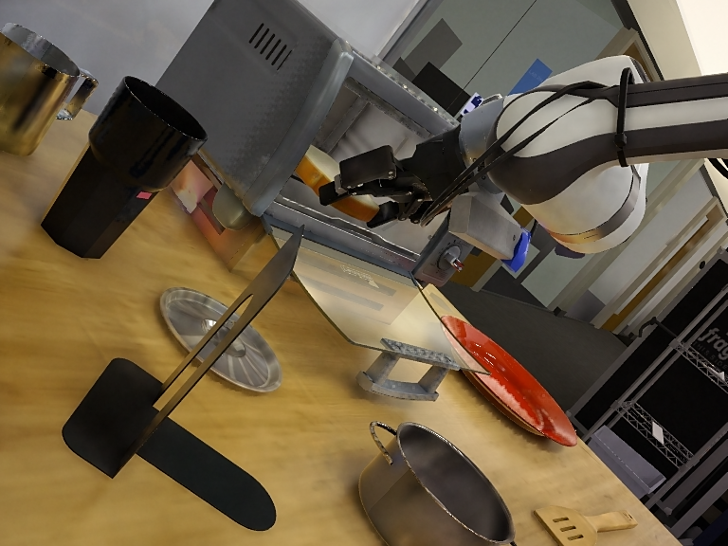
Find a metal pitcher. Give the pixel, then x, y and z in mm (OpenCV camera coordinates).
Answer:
[45, 75], at (-258, -160, 665)

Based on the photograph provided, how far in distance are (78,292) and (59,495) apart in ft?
0.669

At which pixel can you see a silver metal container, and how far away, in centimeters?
(464,505), 68.9 centimeters

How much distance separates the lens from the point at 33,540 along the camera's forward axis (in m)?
0.381

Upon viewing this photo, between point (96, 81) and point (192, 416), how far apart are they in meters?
0.348

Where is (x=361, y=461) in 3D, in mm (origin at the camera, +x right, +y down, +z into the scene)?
(-2, 157, 685)

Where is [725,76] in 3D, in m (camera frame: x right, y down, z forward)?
(0.266, -0.144, 0.604)

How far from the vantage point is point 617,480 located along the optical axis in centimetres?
123.7

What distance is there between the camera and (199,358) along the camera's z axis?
61.4 cm

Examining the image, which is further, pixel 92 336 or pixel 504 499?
pixel 504 499

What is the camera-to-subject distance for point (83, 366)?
0.519 metres

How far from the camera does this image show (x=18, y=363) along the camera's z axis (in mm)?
476

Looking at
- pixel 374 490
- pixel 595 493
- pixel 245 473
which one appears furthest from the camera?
pixel 595 493

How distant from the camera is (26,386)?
1.524ft

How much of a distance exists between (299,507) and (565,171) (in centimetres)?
32.2

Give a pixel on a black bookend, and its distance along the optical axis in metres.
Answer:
(123, 406), 0.512 metres

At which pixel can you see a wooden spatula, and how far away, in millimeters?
[552, 513], 887 millimeters

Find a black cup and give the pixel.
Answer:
(147, 152)

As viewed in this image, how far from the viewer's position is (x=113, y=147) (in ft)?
1.939

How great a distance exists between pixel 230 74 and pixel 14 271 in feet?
1.156

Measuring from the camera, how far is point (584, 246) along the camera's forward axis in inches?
29.21

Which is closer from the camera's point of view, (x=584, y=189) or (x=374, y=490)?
(x=374, y=490)
